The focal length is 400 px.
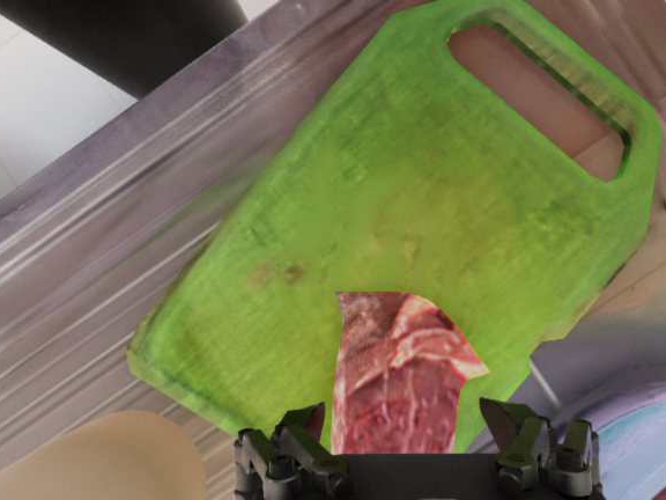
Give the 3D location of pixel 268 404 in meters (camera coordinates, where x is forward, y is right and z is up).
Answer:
(0.241, -0.037, -0.091)

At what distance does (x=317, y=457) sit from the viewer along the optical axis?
0.118 metres

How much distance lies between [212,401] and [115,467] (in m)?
0.058

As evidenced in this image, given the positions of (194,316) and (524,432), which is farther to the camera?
(194,316)

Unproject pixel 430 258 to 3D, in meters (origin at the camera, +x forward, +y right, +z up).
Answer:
(0.231, 0.057, -0.005)

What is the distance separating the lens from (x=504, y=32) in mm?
229

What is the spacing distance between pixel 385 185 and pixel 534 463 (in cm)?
16.1

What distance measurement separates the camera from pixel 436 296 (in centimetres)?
23.1

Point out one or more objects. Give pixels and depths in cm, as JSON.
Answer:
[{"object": "green cutting board", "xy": [520, 240], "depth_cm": 22.7}, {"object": "red raw meat slice", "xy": [376, 401], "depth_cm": 22.5}]

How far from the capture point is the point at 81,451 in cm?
19.8

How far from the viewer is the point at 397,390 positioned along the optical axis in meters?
0.224

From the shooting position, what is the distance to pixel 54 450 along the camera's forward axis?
0.199m

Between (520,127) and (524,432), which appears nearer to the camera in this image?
(524,432)

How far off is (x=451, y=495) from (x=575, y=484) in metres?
0.031

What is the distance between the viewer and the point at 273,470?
108mm

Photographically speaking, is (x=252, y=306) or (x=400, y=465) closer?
(x=400, y=465)

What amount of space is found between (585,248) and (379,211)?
12.1 centimetres

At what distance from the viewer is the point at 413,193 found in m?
0.232
